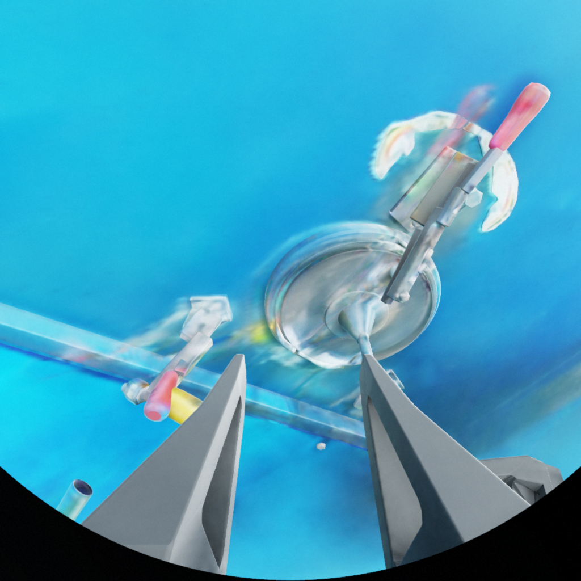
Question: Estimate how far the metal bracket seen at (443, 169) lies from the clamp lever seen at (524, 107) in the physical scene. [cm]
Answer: 5.2 cm.

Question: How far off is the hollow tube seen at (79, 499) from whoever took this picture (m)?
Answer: 0.322 m.

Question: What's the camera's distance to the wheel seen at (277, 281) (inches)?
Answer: 11.0 in.

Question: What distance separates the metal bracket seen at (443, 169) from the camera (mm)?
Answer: 234 mm.

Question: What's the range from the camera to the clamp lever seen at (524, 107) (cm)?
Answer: 19.6 cm.

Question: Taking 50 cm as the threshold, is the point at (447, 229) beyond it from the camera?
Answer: No.

